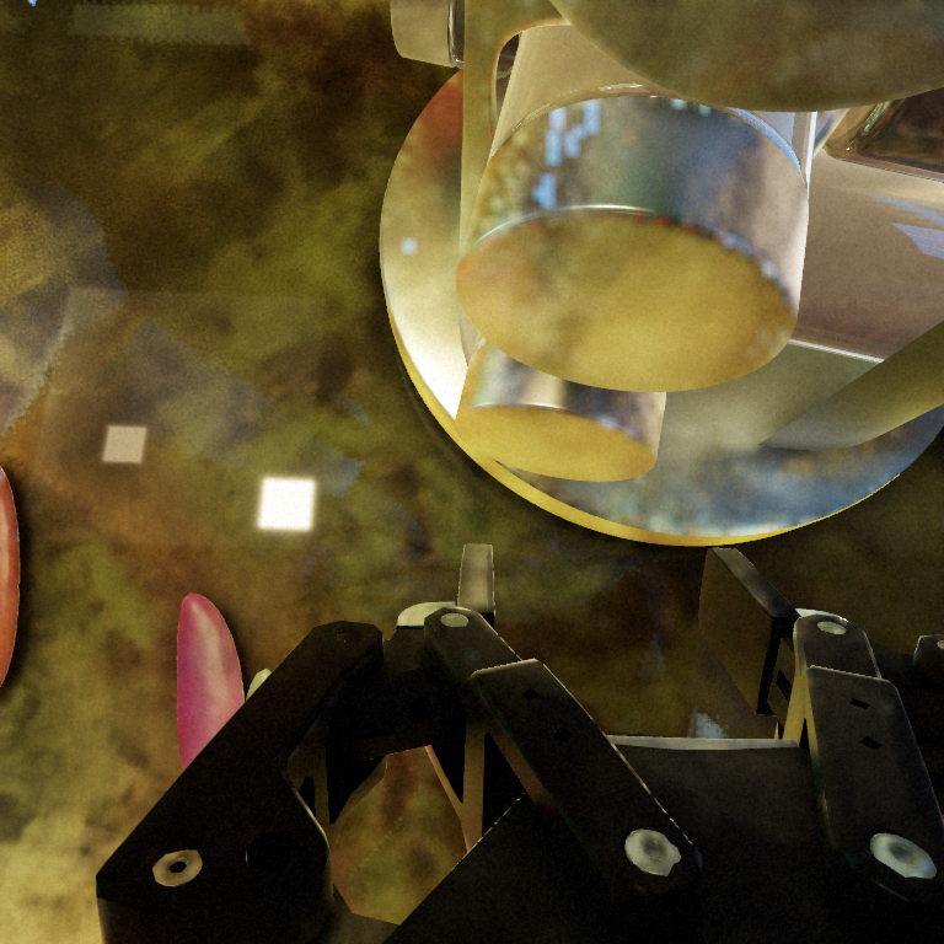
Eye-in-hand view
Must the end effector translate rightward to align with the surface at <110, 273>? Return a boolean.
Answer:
false
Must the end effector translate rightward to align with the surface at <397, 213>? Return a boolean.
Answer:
false
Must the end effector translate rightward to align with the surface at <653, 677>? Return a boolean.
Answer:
true
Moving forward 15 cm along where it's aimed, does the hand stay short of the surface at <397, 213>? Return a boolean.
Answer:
false
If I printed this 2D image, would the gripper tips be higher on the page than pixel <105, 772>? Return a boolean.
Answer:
True.
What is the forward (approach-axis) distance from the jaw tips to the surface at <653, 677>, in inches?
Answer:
The along-axis distance from the fingertips to the surface at <653, 677> works out to 0.6 in.
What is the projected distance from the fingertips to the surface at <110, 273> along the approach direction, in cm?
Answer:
The remaining forward travel before the fingers are even with the surface at <110, 273> is 7.7 cm.
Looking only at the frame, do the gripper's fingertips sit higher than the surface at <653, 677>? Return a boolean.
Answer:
True.
